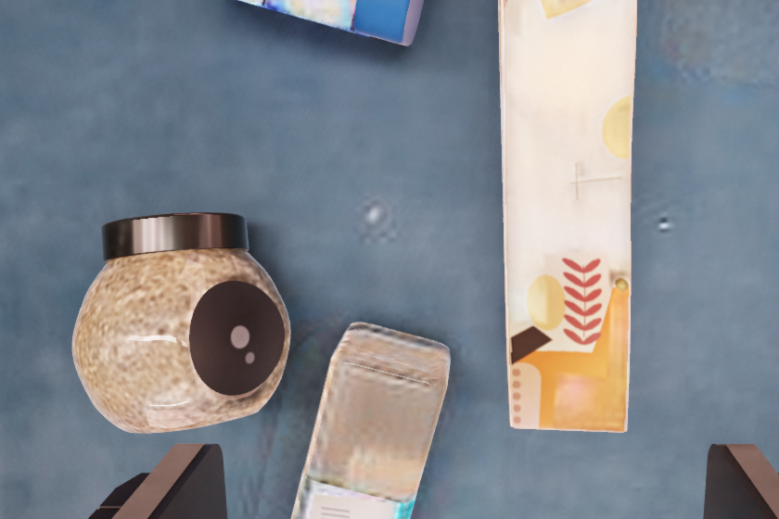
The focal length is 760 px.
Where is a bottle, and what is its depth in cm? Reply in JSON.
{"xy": [360, 422], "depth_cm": 36.5}
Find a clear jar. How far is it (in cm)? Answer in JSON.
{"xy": [153, 316], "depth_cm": 31.9}
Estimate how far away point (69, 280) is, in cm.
40.9
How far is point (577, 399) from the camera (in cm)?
32.8
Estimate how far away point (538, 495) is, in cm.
43.3
